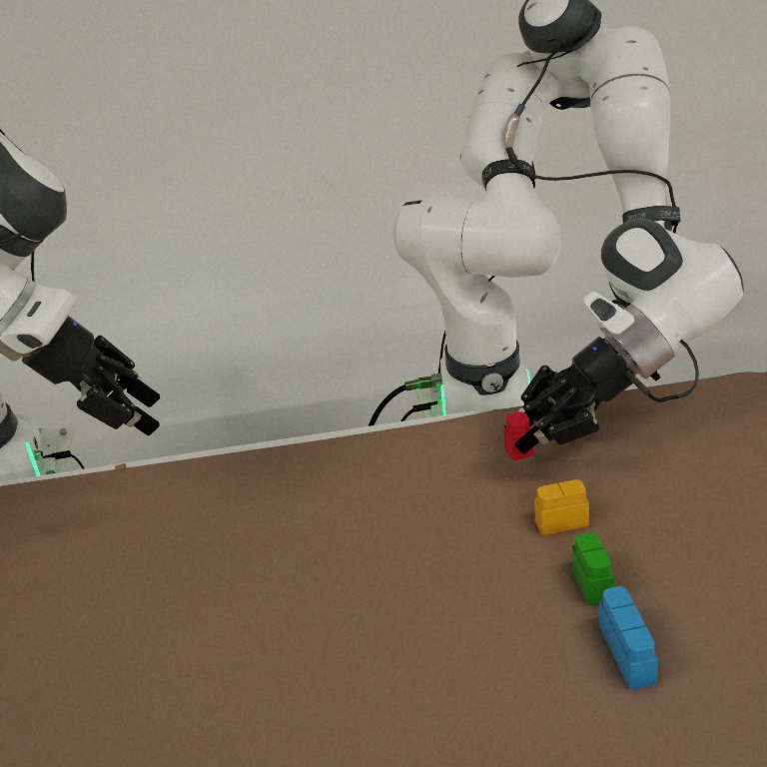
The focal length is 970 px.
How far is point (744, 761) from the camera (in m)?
0.920
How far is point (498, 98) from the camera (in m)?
1.438
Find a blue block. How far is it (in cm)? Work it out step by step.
Position in the image: (621, 643)
Endpoints: (605, 589), (651, 685)
Apparent span = √((651 − 605)² + (685 − 589)²) = 106 px
Physical span ≈ 10.7 cm
Distance = focal length × physical span ÷ apparent span = 970 × 10.7 ÷ 106 = 97.9 cm
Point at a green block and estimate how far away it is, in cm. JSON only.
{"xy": [588, 572], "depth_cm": 108.5}
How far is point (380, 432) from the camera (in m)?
1.430
